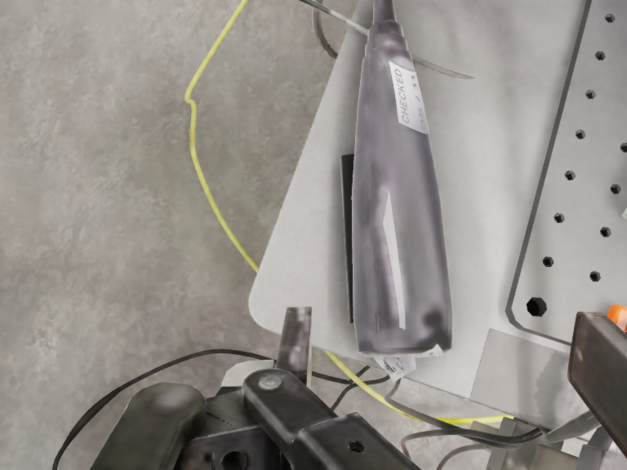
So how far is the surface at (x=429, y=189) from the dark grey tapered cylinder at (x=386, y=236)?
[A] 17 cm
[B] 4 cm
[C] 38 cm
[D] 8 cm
[B]
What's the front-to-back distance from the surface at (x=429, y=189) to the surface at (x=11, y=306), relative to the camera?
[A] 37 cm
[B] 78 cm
[B]
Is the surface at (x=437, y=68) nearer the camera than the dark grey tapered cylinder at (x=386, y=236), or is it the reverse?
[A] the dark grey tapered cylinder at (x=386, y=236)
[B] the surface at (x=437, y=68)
[A]
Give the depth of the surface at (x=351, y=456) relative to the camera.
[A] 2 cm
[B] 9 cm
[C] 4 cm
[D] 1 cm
[B]
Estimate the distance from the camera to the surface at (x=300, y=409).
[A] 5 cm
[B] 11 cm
[B]
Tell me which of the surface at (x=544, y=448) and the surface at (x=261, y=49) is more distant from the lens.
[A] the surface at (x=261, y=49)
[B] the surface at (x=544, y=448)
[A]
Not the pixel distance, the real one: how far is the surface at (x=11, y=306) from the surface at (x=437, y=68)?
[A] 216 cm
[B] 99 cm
[B]
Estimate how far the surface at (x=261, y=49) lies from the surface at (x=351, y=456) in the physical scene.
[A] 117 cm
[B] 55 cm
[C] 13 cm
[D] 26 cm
[A]
